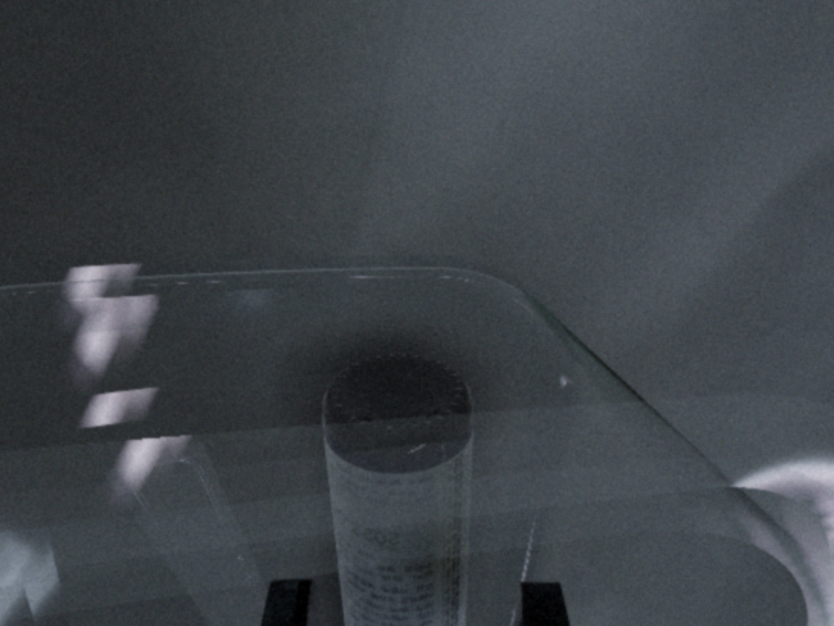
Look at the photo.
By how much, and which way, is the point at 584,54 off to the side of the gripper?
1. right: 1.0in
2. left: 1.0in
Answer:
1
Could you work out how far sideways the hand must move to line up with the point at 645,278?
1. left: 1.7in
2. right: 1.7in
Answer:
2
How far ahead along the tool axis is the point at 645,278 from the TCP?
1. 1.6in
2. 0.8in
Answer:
1
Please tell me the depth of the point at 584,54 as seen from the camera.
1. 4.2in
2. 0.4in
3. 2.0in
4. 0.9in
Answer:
1
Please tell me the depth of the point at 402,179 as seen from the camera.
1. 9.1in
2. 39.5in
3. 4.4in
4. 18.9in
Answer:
3
